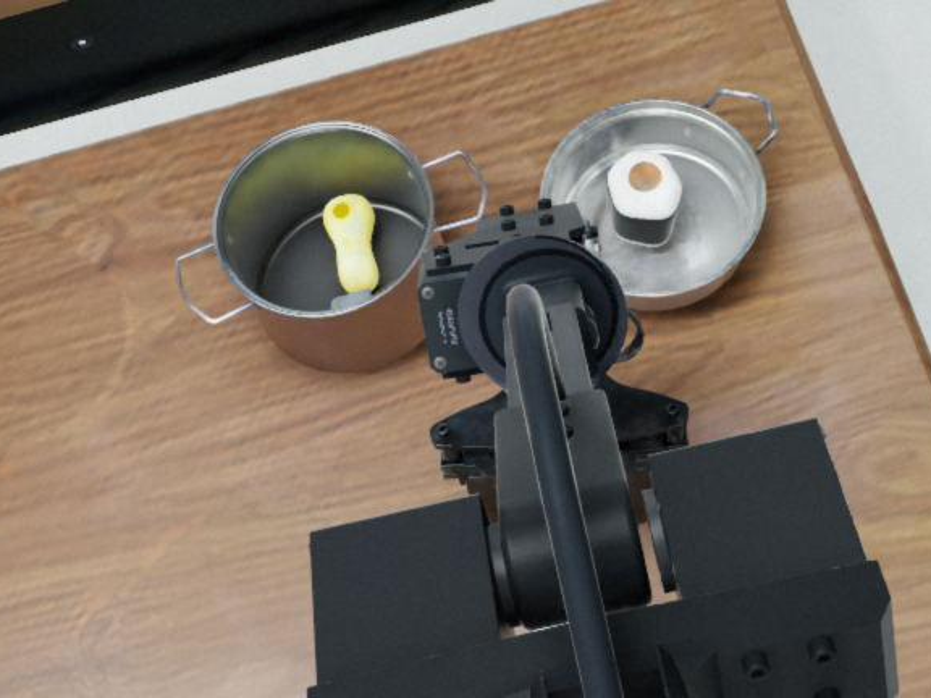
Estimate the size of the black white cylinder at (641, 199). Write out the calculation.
True span ≈ 4.3 cm
Edges: (633, 243), (651, 152)
Span in the image = √((651 - 633)² + (243 - 152)²) = 93 px
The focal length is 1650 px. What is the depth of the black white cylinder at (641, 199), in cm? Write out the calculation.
Depth = focal length × true span / span in the image = 1650 × 4.3 / 93 = 76.3 cm
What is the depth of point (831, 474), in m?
0.309
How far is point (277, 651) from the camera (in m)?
0.697
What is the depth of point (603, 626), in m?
0.273
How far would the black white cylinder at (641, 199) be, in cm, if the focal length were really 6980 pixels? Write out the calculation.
Depth = focal length × true span / span in the image = 6980 × 4.3 / 93 = 322.7 cm
